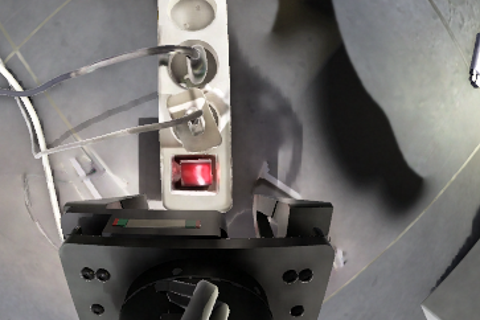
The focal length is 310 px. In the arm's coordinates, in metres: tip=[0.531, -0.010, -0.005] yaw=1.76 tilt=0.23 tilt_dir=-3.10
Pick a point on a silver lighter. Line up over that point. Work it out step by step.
Silver lighter: at (474, 70)
Going straight down, the gripper lands at: (199, 191)
Offset right in the image ≈ 0.330 m
Offset up in the image ≈ 0.133 m
Image right, in the arm's axes = (cos(yaw), sin(yaw)) = (cos(1.76), sin(1.76)) = (-0.188, 0.982)
Image up, in the arm's axes = (-sin(yaw), cos(yaw)) = (-0.982, -0.188)
Move = offset right · image right + offset up · image up = 0.330 · (-0.188, 0.982) + 0.133 · (-0.982, -0.188) = (-0.193, 0.299) m
Target = tip + move = (0.531, -0.010) + (-0.193, 0.299) = (0.338, 0.289) m
Distance to move = √((-0.193)² + 0.299²) = 0.356 m
Already lined up (within 0.02 m)? 0.356 ≥ 0.02, so no
